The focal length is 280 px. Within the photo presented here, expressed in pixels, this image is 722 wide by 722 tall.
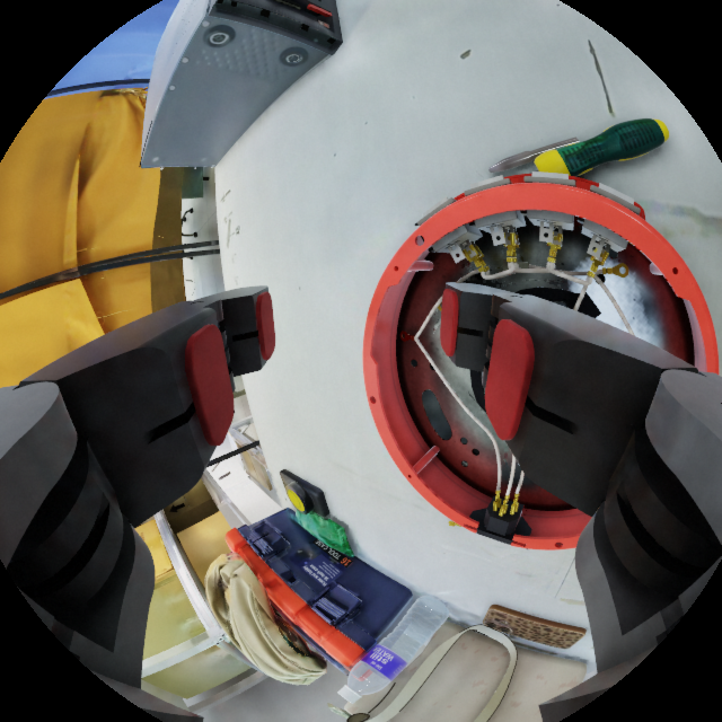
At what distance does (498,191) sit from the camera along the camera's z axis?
101mm

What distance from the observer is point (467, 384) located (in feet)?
0.610

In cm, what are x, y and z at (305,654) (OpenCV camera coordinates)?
(-9.2, 48.4, 28.0)

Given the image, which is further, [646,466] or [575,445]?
[575,445]

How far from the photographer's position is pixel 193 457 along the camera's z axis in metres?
0.063

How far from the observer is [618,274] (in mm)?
101

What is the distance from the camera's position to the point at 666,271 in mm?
60

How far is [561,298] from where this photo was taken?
127 mm

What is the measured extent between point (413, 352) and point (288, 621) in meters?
0.513

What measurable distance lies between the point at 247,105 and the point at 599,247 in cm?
43.4

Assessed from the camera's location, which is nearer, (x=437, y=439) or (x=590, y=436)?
(x=590, y=436)

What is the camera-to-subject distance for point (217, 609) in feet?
1.094

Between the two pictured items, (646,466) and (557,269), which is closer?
(646,466)

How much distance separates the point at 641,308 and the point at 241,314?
20.5 centimetres

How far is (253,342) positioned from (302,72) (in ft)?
1.147

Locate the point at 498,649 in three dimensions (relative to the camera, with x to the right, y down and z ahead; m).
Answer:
(0.215, 0.453, 0.240)

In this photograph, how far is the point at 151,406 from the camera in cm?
5.2
